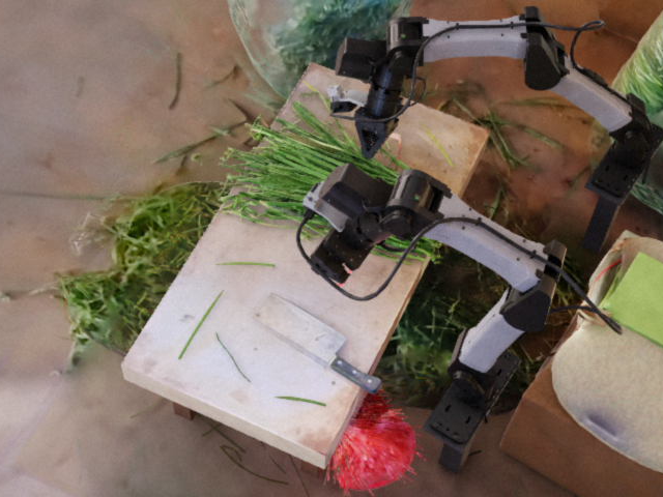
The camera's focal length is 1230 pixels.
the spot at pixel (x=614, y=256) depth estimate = 236 centimeters
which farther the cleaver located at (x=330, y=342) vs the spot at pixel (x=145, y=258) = The spot at pixel (x=145, y=258)
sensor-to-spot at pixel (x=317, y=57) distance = 275 centimeters
